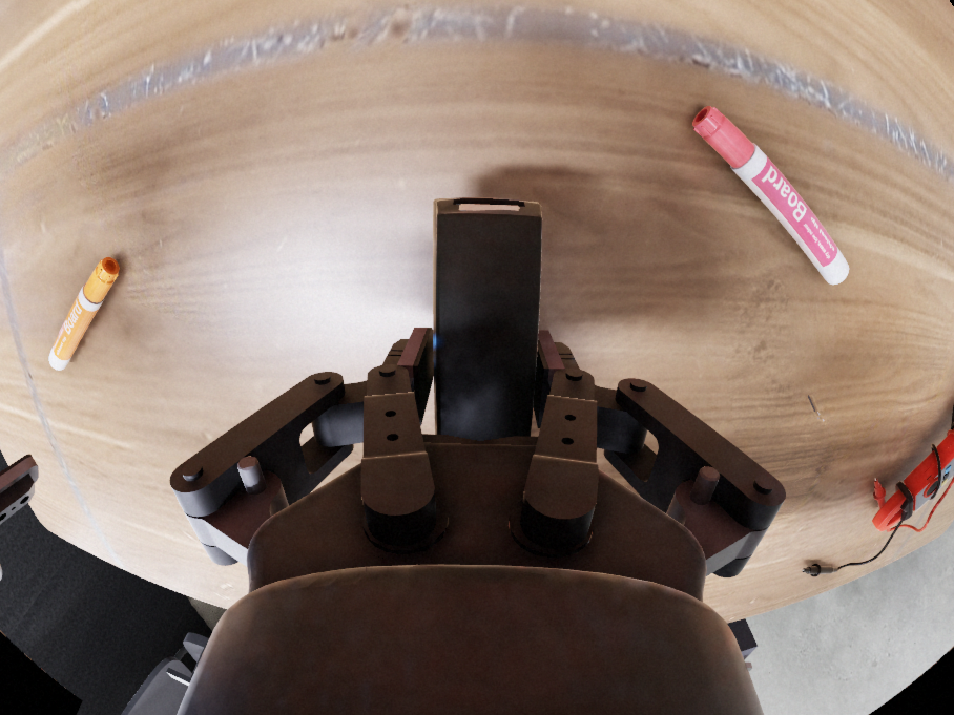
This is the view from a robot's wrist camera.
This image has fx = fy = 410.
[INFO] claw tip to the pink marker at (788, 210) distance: 167 millimeters
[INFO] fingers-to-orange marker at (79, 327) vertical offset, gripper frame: 6 millimeters up
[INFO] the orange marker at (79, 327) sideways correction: 265 millimeters to the left
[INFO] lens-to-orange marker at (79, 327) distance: 184 millimeters
